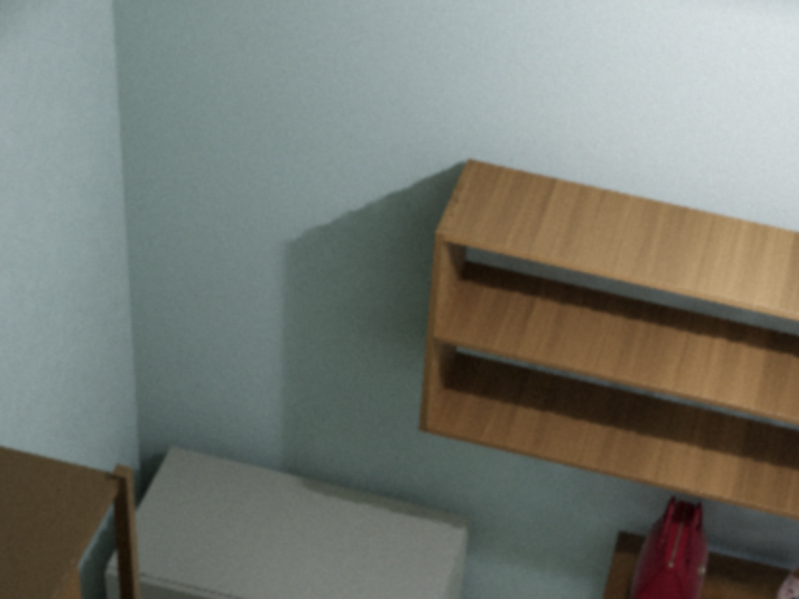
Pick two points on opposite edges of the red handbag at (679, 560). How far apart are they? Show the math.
True span ≈ 15.9 cm
Edge pixels: (640, 551), (705, 567)
Span in the image = √((705 - 640)² + (567 - 551)²) = 67 px
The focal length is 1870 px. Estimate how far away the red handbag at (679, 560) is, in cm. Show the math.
Depth = focal length · true span / span in the image = 1870 · 15.9 / 67 = 443.8 cm
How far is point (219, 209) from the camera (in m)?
4.312
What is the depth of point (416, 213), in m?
4.193
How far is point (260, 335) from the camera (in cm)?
454.8
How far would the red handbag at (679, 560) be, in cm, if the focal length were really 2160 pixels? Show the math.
Depth = focal length · true span / span in the image = 2160 · 15.9 / 67 = 512.6 cm
